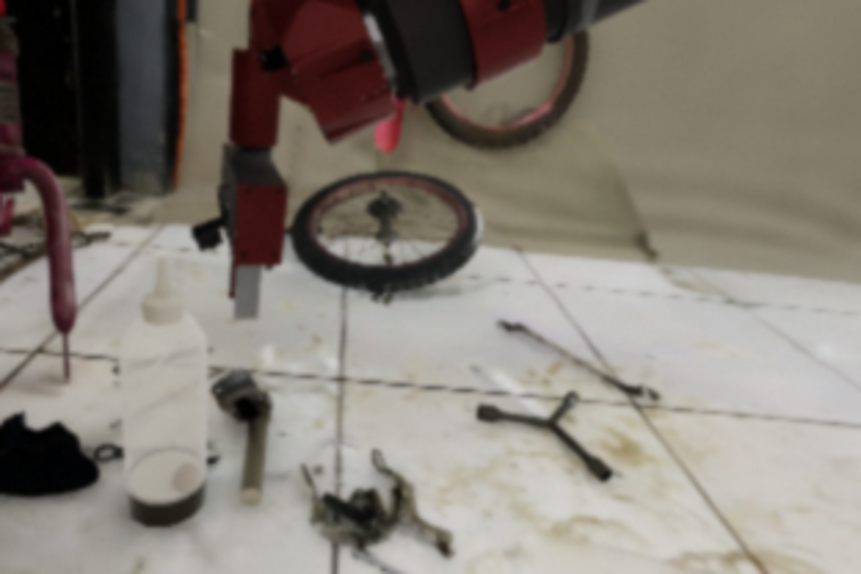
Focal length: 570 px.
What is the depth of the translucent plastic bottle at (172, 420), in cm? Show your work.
Physical size ≈ 7.0 cm
Opposite edges: (121, 420), (206, 420)
Size in the image = 206 - 121 = 85 px
Distance = focal length × physical size / size in the image = 570 × 7.0 / 85 = 46.9 cm
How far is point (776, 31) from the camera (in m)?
1.40
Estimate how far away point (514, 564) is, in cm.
52.4
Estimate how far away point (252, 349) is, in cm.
82.1
